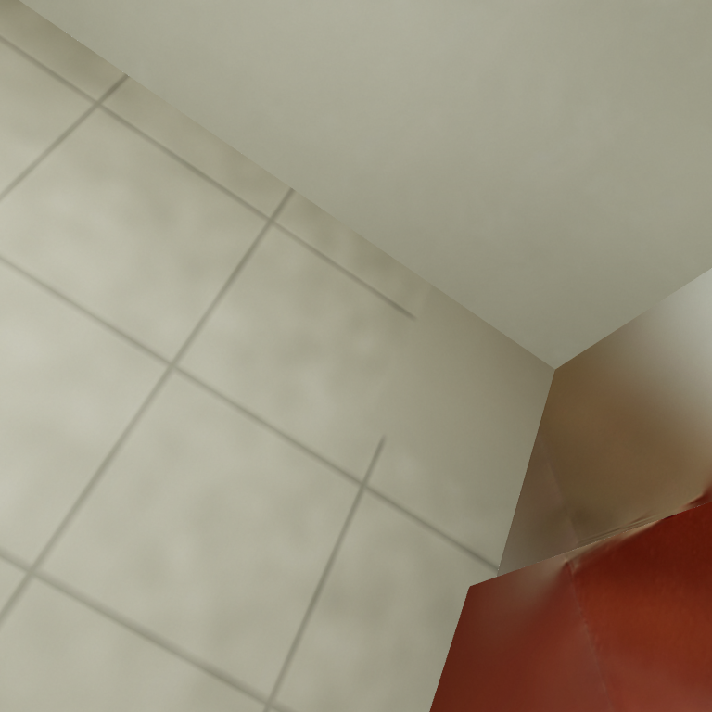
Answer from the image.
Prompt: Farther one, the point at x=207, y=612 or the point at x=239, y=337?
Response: the point at x=239, y=337

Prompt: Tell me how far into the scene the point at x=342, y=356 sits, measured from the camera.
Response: 1.70 m

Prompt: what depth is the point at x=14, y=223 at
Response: 1.49 m

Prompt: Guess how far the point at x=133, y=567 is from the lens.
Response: 1.32 m

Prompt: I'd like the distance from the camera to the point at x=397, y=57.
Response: 1.50 m

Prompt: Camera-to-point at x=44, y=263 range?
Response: 1.49 m

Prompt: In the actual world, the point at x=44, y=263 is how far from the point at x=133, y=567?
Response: 0.60 m

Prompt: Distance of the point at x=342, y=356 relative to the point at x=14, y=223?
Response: 0.71 m

